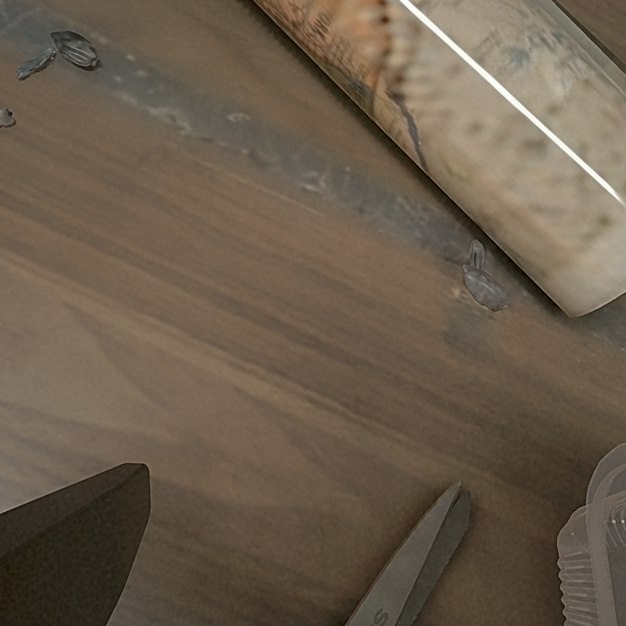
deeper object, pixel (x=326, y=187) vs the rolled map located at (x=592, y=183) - pixel (x=326, y=187)
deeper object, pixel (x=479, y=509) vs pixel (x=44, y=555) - pixel (x=479, y=509)
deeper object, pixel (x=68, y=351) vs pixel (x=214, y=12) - pixel (x=214, y=12)
